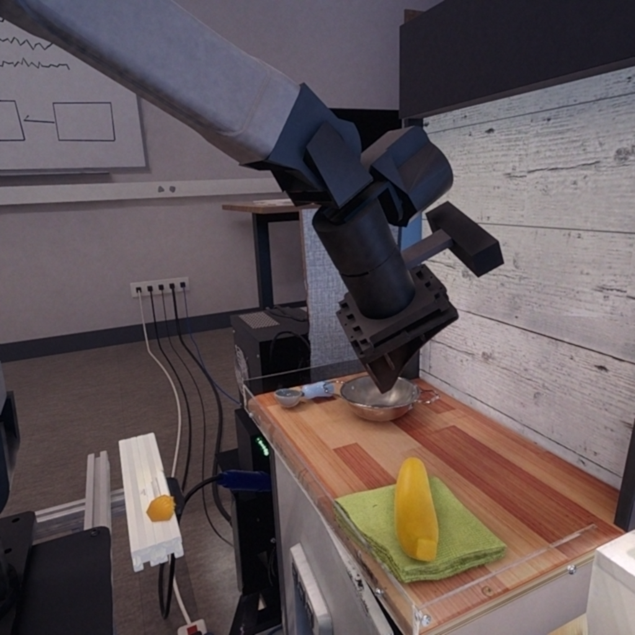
- Distance of the point at (78, 386) from the lens? Answer in a sentence.
- The z-distance from the camera to the point at (78, 386) is 206.1 centimeters.
- Figure out whether the point at (163, 71) or the silver metal bowl at (368, 407) is nearer the camera. Answer in a sentence.
- The silver metal bowl at (368, 407) and the point at (163, 71) differ in depth, and the closer of them is the point at (163, 71).
- Tell me the distance from the viewpoint to the yellow banana at (420, 521). Answer in a sentence.
- The camera's distance to the yellow banana at (420, 521) comes out to 33.5 centimeters.
- Distance from the yellow banana at (420, 521) to the ice cream scoop at (291, 400)? Answer in a sentence.
- The straight-line distance between the ice cream scoop at (291, 400) and the yellow banana at (420, 521) is 27.5 centimeters.
- If you stretched a string from the point at (419, 59) straight to the silver metal bowl at (368, 407), how long would it be? Answer in a sentence.
- The distance separating the point at (419, 59) and the silver metal bowl at (368, 407) is roughly 39.9 centimeters.
- Could you estimate how far the ice cream scoop at (291, 400) is from the camera? Answer in a sentence.
- The estimated depth of the ice cream scoop at (291, 400) from the camera is 58.5 centimeters.
